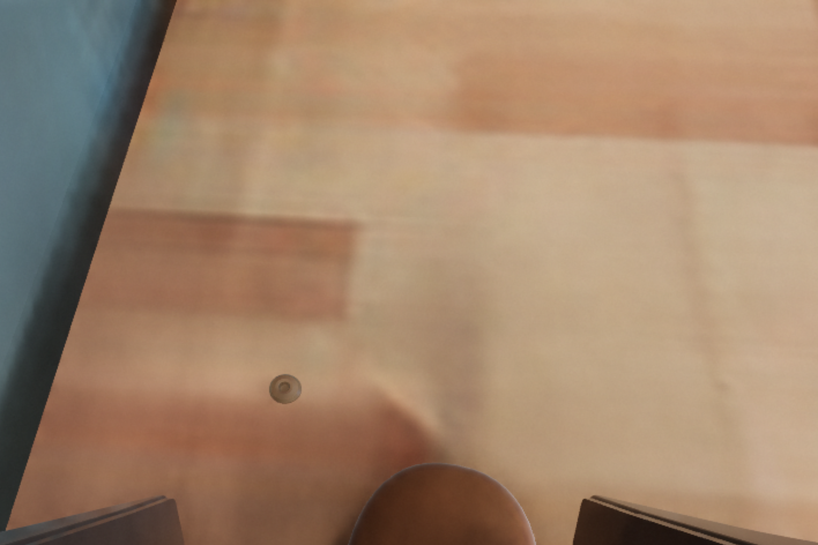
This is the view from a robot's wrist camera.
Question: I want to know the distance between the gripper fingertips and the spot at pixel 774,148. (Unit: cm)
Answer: 14.4 centimetres in a straight line.

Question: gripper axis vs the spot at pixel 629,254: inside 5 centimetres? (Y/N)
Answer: N

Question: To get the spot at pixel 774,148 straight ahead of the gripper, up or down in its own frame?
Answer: It's up.

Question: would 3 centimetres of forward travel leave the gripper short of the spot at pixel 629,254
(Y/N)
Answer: Y

